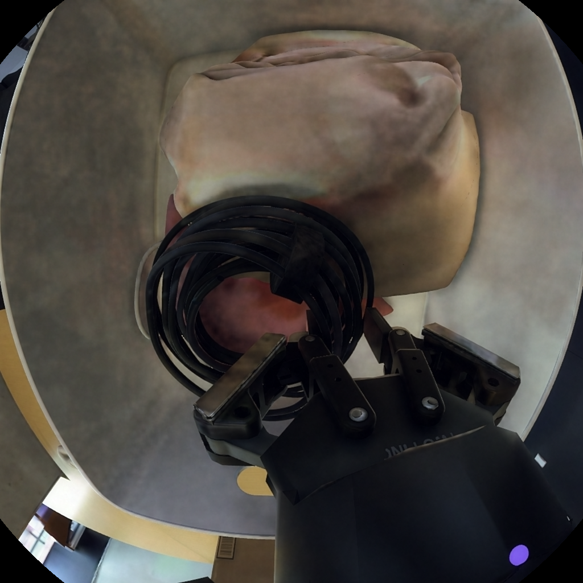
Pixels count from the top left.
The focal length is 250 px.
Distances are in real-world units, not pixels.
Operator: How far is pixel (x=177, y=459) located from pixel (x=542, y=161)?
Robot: 33.4 centimetres
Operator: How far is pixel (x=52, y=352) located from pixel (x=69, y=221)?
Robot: 7.5 centimetres
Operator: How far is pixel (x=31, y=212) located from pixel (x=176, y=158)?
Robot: 8.8 centimetres
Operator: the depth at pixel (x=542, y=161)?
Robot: 8.4 centimetres
